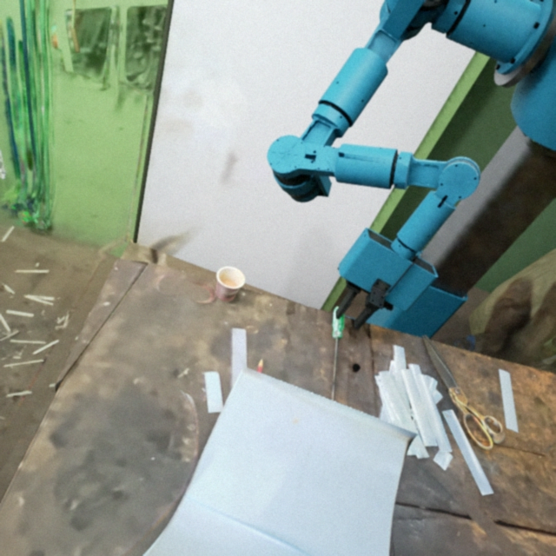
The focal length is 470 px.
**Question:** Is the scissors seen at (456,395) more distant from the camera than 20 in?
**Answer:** yes

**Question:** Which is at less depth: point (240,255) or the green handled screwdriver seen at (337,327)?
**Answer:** the green handled screwdriver seen at (337,327)

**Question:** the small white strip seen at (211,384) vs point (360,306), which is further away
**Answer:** point (360,306)

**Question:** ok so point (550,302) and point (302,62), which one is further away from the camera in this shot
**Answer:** point (550,302)

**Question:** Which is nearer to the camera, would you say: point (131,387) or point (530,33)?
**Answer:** point (131,387)

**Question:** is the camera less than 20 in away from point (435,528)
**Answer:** no

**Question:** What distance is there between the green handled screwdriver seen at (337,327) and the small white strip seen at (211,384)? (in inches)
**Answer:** 10.7 in

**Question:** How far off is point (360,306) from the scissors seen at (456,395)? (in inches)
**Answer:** 57.9 in

